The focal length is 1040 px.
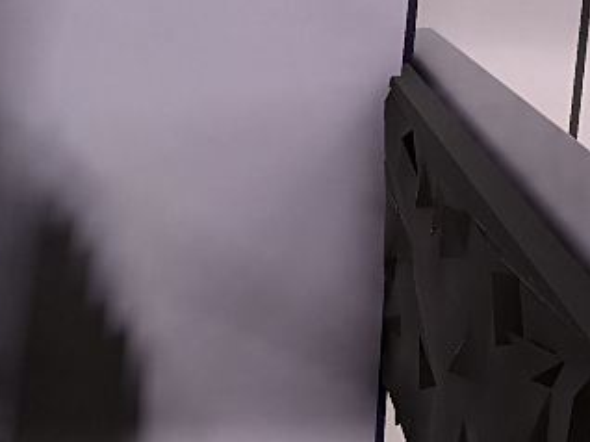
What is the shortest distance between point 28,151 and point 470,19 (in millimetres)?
99

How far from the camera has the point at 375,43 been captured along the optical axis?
0.247 feet

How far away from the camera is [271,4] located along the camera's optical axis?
74 millimetres

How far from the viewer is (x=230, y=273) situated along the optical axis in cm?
7.4

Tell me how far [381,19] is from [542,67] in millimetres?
89

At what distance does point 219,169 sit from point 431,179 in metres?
0.02

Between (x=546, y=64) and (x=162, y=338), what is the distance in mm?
101

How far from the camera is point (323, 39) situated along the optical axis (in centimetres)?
7.5

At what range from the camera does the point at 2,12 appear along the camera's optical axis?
7.1 centimetres

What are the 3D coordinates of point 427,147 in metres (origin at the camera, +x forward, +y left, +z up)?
(0.064, -0.008, 0.004)

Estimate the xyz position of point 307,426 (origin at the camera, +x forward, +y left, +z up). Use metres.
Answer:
(0.076, -0.001, -0.015)

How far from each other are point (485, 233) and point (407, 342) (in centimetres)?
1.8

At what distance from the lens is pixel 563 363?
44 mm

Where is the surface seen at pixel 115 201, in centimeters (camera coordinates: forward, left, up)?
(7.3, 1.3, 0.1)

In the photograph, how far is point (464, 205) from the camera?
5.7cm

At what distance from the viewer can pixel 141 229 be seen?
0.07 meters

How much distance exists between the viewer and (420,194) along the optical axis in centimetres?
6.4

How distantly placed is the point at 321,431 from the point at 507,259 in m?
0.03
